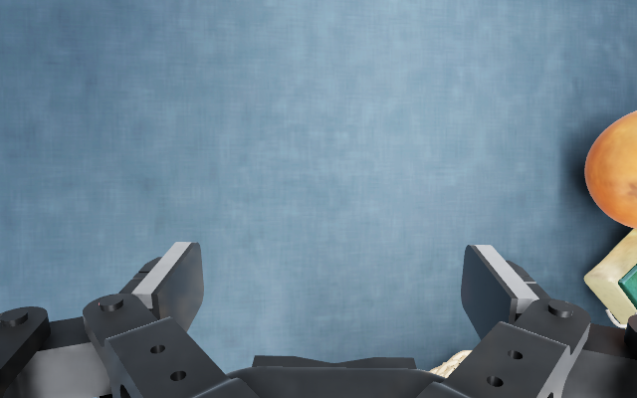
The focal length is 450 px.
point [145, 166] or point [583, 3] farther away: Point [583, 3]
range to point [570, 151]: 30 centimetres
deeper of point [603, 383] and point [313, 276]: Point [313, 276]
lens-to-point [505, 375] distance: 7 centimetres
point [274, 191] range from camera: 27 centimetres
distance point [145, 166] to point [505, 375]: 23 centimetres
